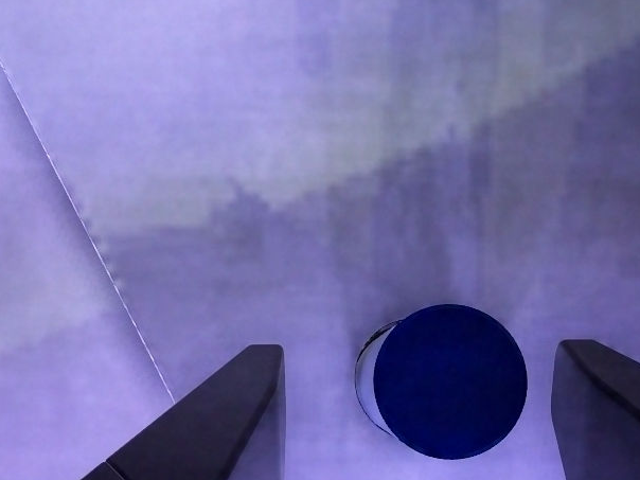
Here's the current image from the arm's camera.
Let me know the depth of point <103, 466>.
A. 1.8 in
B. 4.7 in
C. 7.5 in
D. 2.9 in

D

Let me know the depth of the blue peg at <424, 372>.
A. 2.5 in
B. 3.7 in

B

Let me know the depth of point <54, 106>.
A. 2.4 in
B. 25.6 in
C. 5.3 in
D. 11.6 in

C

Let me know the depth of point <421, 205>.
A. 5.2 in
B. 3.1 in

A

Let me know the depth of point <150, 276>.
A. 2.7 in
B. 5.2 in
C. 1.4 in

B

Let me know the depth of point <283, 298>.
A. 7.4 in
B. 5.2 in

B

